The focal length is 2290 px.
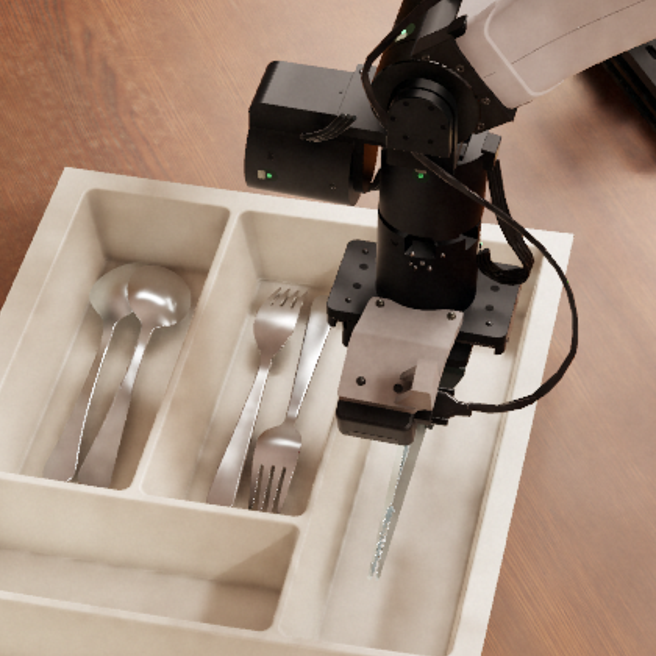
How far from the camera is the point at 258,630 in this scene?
4.247 feet

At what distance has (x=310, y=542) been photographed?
4.215 ft

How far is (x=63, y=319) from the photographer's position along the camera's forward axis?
1.448 metres

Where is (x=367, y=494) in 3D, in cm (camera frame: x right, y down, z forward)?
(2.4, 9.9, 136.2)

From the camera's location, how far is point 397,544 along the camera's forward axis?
133.5 centimetres

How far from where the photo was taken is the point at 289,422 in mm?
1391

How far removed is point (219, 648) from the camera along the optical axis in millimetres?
1241

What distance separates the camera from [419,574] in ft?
4.327

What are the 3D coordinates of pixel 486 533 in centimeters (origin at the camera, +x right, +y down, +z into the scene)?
(8.8, 11.5, 127.4)

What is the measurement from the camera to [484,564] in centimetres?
125.8
